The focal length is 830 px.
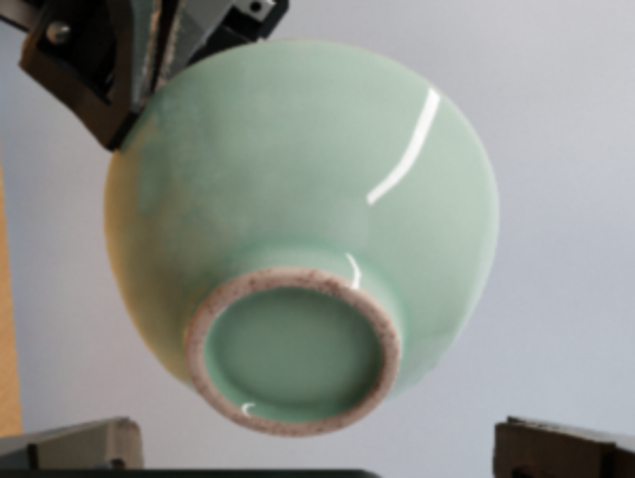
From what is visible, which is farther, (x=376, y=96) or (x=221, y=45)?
(x=221, y=45)

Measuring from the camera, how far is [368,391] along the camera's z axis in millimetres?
209

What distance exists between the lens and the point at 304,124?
0.202 meters

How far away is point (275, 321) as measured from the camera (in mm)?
202

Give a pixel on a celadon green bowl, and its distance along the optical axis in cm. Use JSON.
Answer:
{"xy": [357, 275], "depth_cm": 19.5}

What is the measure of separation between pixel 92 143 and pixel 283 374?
69.6 cm

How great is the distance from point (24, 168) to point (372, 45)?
381 mm

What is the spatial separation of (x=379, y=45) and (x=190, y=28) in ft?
1.939

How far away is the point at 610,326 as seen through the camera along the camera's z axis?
89.2 cm

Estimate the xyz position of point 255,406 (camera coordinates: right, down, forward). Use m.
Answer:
(-0.016, 0.043, 0.215)

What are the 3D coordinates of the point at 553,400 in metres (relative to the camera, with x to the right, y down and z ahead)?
(0.259, 0.178, 0.917)

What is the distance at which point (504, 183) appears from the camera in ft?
2.805

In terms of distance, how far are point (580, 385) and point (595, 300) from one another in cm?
9.9

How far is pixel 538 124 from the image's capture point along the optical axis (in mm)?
838

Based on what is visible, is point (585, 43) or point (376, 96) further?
point (585, 43)

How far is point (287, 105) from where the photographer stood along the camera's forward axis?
206mm

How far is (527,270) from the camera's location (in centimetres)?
87.9

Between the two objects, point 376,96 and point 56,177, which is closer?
point 376,96
